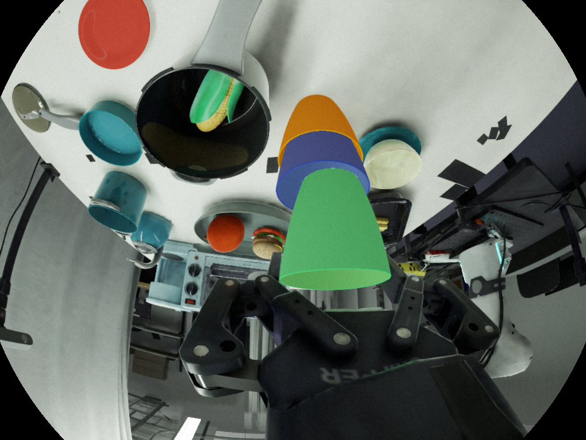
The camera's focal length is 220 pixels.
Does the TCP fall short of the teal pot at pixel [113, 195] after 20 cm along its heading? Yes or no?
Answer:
no
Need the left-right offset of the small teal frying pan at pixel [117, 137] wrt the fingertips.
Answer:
left: 29 cm
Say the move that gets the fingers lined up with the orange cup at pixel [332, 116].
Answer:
right: 0 cm and up: 12 cm
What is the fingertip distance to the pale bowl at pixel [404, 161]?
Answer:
20 cm
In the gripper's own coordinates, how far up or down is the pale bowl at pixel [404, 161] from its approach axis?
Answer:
up: 8 cm
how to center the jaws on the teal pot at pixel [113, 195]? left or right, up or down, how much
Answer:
left: 34 cm and up: 4 cm
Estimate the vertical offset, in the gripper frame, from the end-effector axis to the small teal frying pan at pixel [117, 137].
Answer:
up: 13 cm
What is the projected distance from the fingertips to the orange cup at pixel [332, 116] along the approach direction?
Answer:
3 cm
